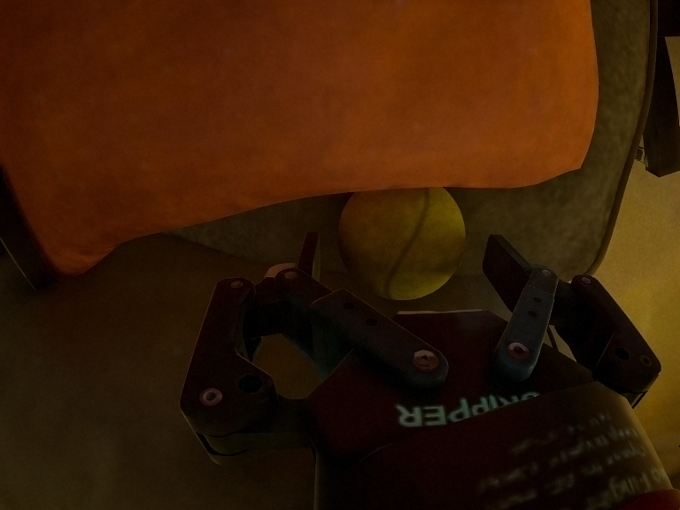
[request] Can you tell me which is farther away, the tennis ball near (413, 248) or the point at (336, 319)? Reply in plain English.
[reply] Between the tennis ball near (413, 248) and the point at (336, 319), the one lying at greater depth is the tennis ball near (413, 248).
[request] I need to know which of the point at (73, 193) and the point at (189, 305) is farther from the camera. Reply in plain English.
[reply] Looking at the point at (73, 193) and the point at (189, 305), the one further back is the point at (189, 305).
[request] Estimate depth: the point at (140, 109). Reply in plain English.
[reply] From the lens, the point at (140, 109) is about 6.0 cm away.
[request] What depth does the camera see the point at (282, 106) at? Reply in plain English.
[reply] The point at (282, 106) appears at a camera distance of 6.1 cm.
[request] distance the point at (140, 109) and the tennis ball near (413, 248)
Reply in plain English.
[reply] Going straight from the point at (140, 109) to the tennis ball near (413, 248) covers 10.9 cm.
